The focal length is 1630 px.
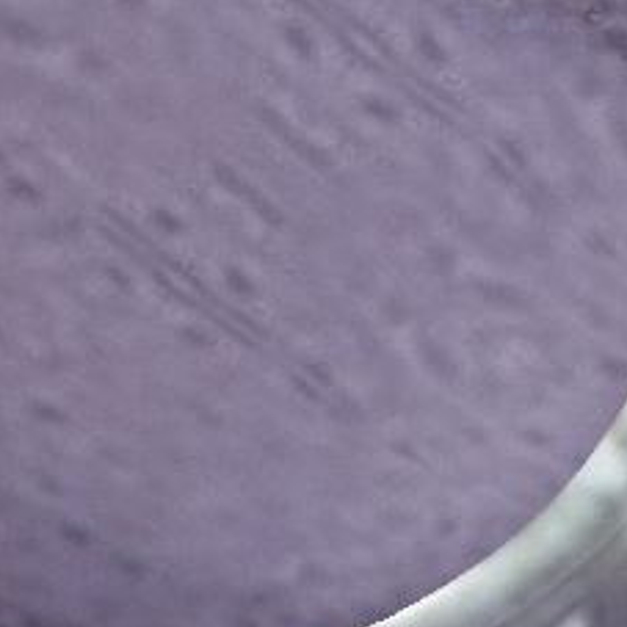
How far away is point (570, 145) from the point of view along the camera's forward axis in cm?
12.2

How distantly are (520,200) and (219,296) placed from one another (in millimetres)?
24

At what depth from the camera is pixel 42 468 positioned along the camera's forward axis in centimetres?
13.2

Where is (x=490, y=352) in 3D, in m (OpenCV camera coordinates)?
(0.014, 0.003, 0.129)

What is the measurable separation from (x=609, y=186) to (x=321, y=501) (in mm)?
35

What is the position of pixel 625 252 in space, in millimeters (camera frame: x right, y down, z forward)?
(24, -5, 126)

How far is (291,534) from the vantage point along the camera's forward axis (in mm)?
135

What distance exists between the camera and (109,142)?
0.399 feet

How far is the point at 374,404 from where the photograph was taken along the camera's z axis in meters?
0.13

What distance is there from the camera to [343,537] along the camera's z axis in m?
0.14

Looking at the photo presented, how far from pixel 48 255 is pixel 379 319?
1.01 inches

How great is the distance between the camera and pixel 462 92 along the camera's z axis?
121 mm

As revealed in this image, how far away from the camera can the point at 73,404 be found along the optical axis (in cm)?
13.0

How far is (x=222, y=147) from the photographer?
12.2 cm

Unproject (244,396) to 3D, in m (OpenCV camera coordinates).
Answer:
(-0.005, 0.007, 0.130)
